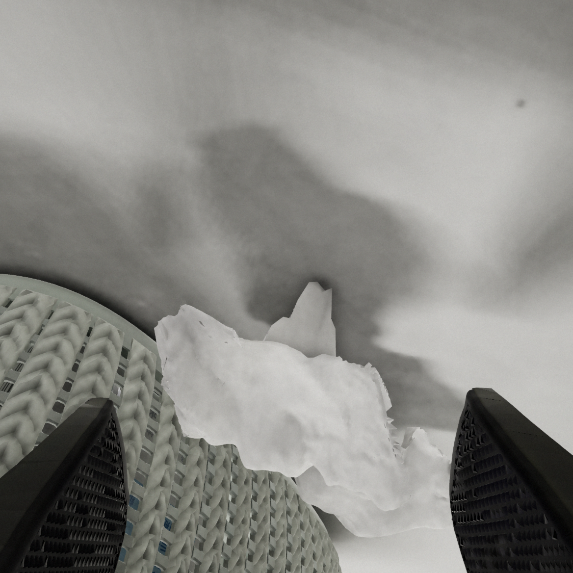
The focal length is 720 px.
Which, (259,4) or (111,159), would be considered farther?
(111,159)

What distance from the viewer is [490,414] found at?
4.04 inches

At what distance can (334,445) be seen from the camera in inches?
4.61

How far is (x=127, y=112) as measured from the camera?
114 millimetres

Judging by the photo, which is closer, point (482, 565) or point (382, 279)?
point (482, 565)

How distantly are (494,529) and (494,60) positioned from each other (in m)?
0.062

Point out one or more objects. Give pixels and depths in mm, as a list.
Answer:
- crumpled tissue (227, 396): 113 mm

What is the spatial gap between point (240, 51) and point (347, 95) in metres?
0.016

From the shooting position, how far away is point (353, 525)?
16.3 centimetres

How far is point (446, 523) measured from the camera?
0.161m

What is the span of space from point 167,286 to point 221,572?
0.064 metres

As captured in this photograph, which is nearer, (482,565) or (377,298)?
(482,565)

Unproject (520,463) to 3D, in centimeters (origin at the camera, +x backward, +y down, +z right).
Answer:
(-8.9, 2.2, 2.9)

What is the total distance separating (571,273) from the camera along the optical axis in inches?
4.80

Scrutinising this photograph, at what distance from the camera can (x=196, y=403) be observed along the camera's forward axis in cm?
10.9

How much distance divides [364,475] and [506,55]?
6.6cm

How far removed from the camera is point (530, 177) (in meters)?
0.107

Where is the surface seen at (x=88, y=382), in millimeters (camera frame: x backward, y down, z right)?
(-140, 19, -38)
